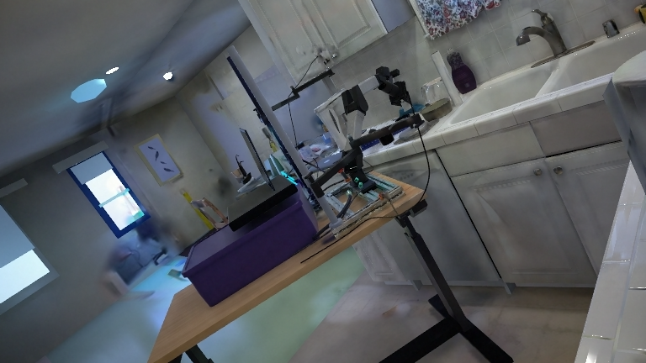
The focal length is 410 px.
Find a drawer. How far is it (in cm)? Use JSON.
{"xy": [496, 150], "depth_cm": 166.4}
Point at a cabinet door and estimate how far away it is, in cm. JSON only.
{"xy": [518, 201], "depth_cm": 172.2}
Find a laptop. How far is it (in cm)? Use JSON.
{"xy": [237, 215], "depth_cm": 156.9}
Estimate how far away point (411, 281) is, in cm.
248.3
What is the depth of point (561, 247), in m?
1.714
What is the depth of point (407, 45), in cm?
234.4
